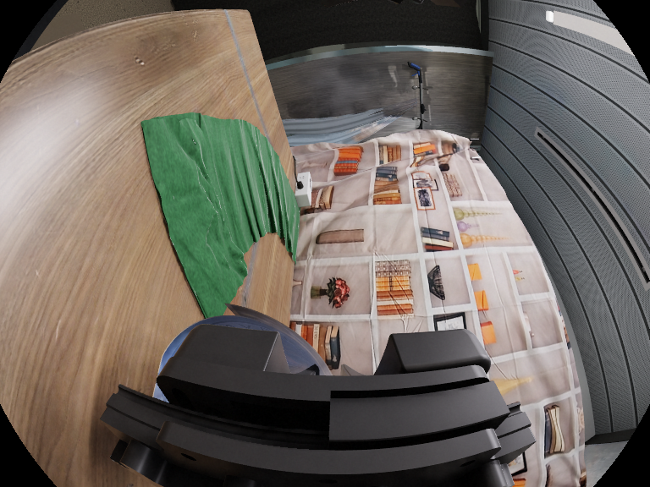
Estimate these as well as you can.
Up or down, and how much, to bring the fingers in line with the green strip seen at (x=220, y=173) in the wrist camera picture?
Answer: 9.5cm up
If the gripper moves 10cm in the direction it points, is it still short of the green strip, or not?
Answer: Yes
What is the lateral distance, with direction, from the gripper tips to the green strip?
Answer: 18.7cm left
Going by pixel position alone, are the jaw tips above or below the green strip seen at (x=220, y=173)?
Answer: Below
